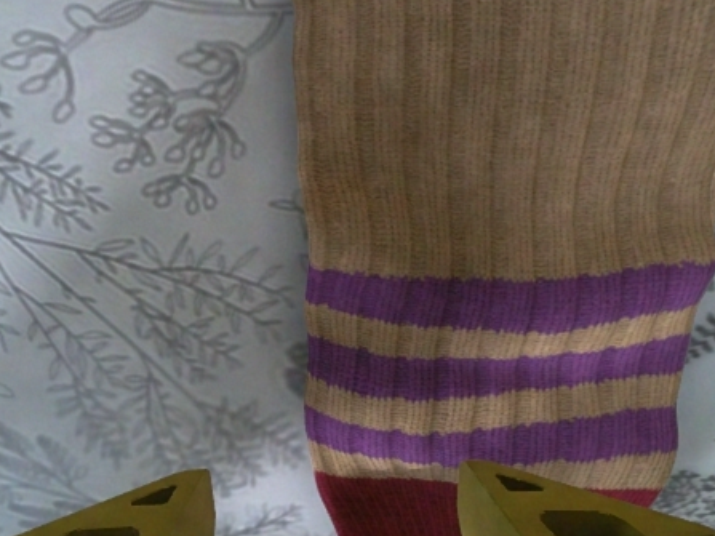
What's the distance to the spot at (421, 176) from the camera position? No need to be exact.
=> approx. 10cm
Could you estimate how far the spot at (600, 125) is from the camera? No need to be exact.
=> approx. 10cm
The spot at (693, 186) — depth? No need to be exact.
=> approx. 11cm
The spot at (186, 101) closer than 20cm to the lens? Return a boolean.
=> true
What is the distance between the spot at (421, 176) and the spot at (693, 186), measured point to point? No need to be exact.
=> approx. 6cm
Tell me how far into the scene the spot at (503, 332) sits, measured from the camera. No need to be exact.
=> approx. 11cm
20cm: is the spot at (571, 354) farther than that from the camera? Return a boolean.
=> false
